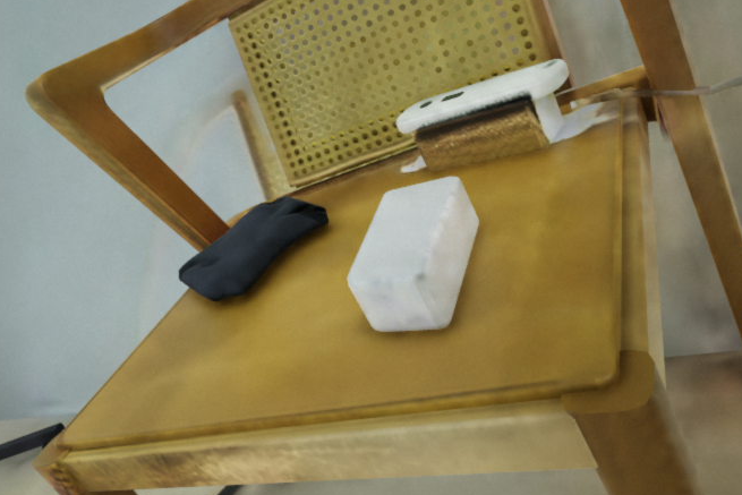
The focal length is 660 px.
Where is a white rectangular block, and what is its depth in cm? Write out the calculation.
Location: (408, 230)
Edges: (363, 238), (466, 268)
Size in the image = √((466 - 363)² + (268 - 238)²) = 107 px
Physical size ≈ 7.2 cm
Distance from the camera = focal length × physical size / size in the image = 660 × 7.2 / 107 = 44.4 cm
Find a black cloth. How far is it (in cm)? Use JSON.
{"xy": [214, 281], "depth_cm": 60.2}
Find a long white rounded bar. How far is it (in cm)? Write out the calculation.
Location: (520, 124)
Edges: (416, 144), (557, 101)
Size in the image = √((557 - 416)² + (144 - 101)²) = 147 px
Physical size ≈ 13.0 cm
Distance from the camera = focal length × physical size / size in the image = 660 × 13.0 / 147 = 58.4 cm
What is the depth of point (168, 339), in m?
0.603
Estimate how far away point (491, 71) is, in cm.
65.6
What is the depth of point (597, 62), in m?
0.718
